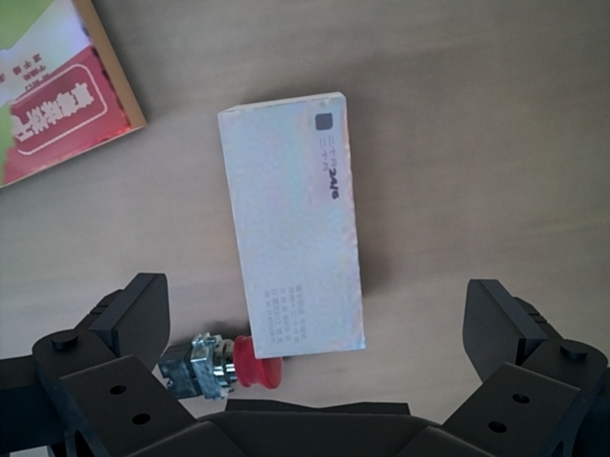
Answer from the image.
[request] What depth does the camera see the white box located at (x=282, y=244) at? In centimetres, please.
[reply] around 24.9 centimetres
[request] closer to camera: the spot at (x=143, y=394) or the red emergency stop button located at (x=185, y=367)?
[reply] the spot at (x=143, y=394)
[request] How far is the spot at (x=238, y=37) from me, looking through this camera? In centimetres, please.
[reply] around 27.9 centimetres
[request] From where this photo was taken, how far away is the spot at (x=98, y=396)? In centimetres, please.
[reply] around 7.8 centimetres
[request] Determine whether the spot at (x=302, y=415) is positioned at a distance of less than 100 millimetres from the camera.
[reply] yes
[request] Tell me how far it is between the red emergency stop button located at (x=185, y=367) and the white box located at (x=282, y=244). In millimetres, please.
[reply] around 116 millimetres
